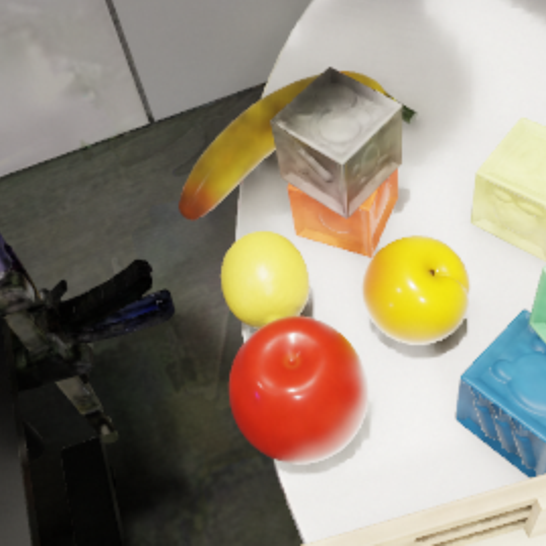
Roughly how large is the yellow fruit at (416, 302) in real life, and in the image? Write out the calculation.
Actual size ≈ 6.1 cm
Opposite edges: (416, 235), (416, 345)
Size in the image = 345 - 235 = 110 px
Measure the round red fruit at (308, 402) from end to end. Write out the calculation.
Actual size ≈ 7.5 cm
Opposite edges: (245, 339), (348, 442)
Size in the image = √((348 - 245)² + (442 - 339)²) = 146 px
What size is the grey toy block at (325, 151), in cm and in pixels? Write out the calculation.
Actual size ≈ 7.9 cm
Opposite edges: (294, 186), (380, 93)
Size in the image = √((380 - 294)² + (186 - 93)²) = 127 px
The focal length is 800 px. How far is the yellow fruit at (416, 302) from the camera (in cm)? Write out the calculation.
Depth = focal length × actual size / size in the image = 800 × 6.1 / 110 = 44.4 cm
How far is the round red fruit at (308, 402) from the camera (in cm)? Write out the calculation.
Depth = focal length × actual size / size in the image = 800 × 7.5 / 146 = 41.1 cm
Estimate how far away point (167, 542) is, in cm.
114.8
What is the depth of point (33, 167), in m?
1.659
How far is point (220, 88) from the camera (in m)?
1.643
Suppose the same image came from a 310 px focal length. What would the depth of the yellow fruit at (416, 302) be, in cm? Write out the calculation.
Depth = focal length × actual size / size in the image = 310 × 6.1 / 110 = 17.2 cm
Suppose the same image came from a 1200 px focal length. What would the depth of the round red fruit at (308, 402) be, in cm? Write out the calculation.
Depth = focal length × actual size / size in the image = 1200 × 7.5 / 146 = 61.6 cm
